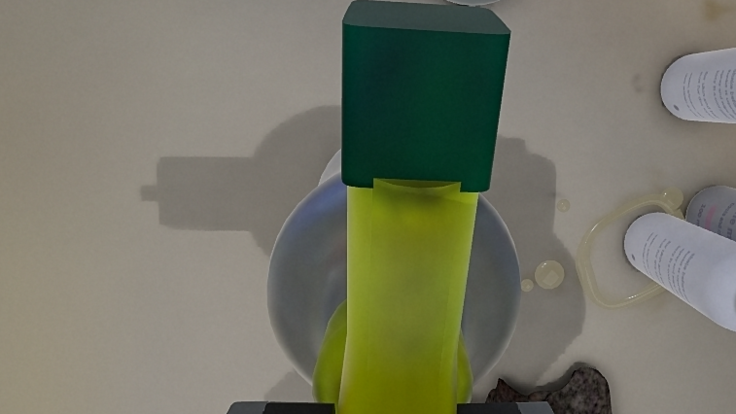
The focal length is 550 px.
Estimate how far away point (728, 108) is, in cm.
25.3
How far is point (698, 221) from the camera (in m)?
0.308
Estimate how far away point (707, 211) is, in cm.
30.2
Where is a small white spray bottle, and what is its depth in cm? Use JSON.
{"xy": [654, 240], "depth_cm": 29.0}
